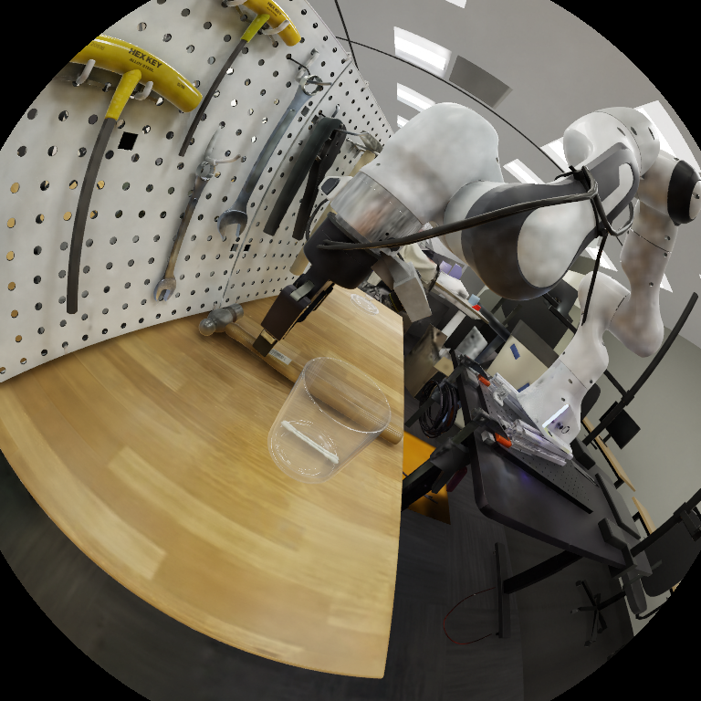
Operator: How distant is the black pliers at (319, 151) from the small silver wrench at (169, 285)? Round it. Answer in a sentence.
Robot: Between the small silver wrench at (169, 285) and the black pliers at (319, 151), the distance is 25 centimeters.
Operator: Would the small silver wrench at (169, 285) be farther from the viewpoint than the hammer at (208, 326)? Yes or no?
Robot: No.
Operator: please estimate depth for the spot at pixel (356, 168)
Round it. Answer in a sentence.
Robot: The depth of the spot at pixel (356, 168) is 38 centimeters.
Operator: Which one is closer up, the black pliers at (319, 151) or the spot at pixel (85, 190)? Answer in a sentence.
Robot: Of the black pliers at (319, 151) and the spot at pixel (85, 190), the camera is closer to the spot at pixel (85, 190).
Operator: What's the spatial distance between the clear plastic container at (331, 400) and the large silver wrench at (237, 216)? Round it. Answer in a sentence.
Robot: Measured in 3D, the distance from the clear plastic container at (331, 400) to the large silver wrench at (237, 216) is 23 centimeters.
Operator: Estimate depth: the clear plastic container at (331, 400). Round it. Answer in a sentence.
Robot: The z-distance from the camera to the clear plastic container at (331, 400) is 29 centimeters.
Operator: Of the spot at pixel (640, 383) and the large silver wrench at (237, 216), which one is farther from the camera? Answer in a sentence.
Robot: Between the spot at pixel (640, 383) and the large silver wrench at (237, 216), the one that lies farther from the camera is the spot at pixel (640, 383).
